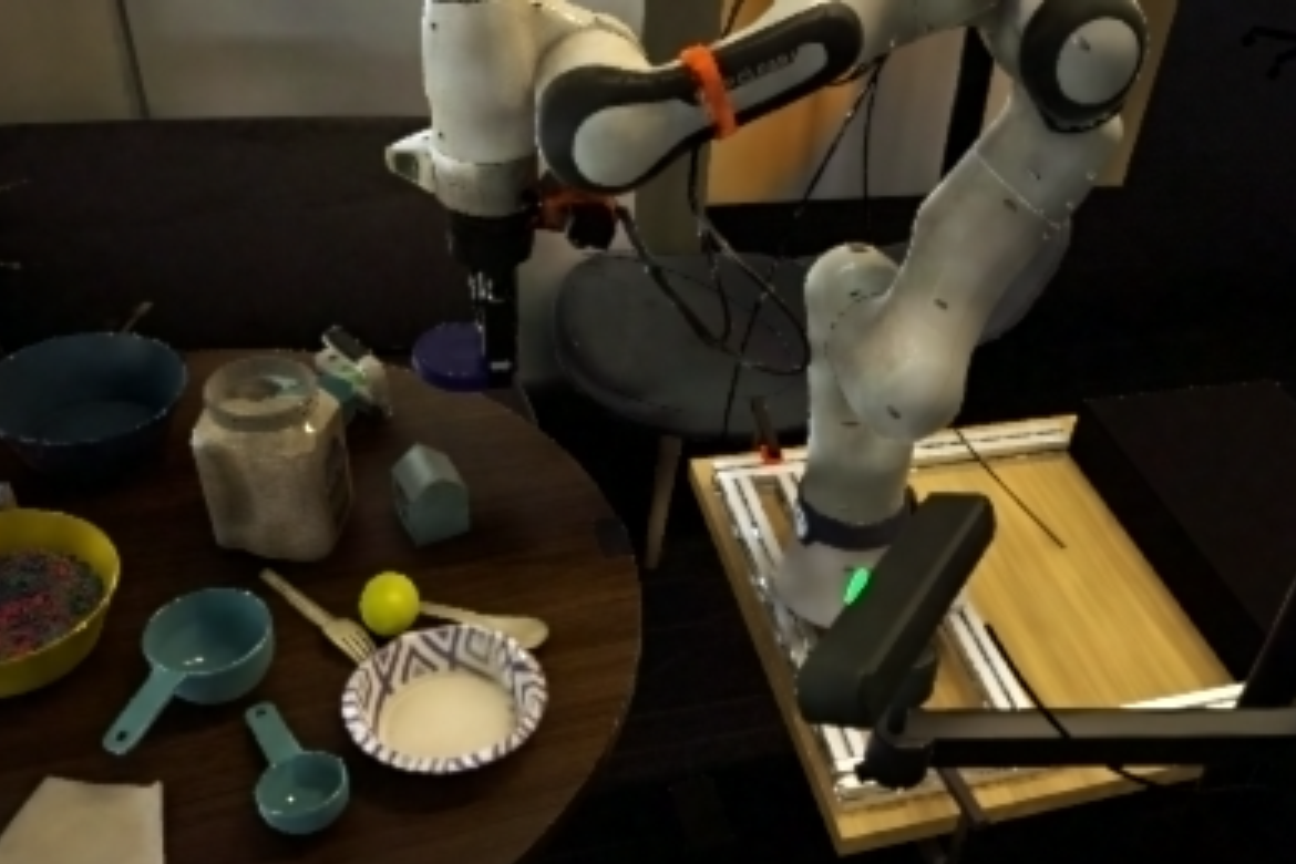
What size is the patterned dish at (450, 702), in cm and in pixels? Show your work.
Actual size ≈ 15.1 cm
Opposite edges: (342, 697), (544, 697)
Apparent size = 544 − 342 = 202 px
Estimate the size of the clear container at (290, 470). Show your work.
Actual size ≈ 17.2 cm
Opposite edges: (257, 359), (285, 557)
Apparent size = √((285 − 257)² + (557 − 359)²) = 200 px
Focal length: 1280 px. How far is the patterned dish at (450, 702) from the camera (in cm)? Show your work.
Distance = focal length × actual size ÷ apparent size = 1280 × 15.1 ÷ 202 = 95.7 cm
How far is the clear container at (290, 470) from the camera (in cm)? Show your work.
Distance = focal length × actual size ÷ apparent size = 1280 × 17.2 ÷ 200 = 110.1 cm
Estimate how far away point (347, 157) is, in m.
2.35
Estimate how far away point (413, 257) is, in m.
2.40
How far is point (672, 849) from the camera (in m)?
2.20
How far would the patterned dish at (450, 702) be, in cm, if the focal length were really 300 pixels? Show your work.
Distance = focal length × actual size ÷ apparent size = 300 × 15.1 ÷ 202 = 22.4 cm
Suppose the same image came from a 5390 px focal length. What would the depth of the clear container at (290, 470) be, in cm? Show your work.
Distance = focal length × actual size ÷ apparent size = 5390 × 17.2 ÷ 200 = 463.5 cm
